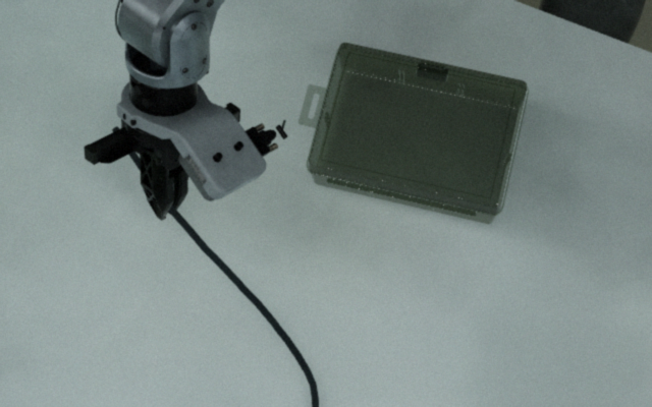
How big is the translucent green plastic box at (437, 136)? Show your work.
Real size ≈ 18.0 cm
Opposite edges: (302, 107), (515, 154)
Size in pixels = √((515 - 302)² + (154 - 107)²) = 218 px
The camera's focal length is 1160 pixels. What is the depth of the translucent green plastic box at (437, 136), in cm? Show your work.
Depth = focal length × real size / size in pixels = 1160 × 18.0 / 218 = 95.8 cm
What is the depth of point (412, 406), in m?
0.940
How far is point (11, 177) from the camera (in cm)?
100.8
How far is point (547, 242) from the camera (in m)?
0.973
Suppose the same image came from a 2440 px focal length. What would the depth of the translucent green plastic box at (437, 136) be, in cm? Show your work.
Depth = focal length × real size / size in pixels = 2440 × 18.0 / 218 = 201.5 cm
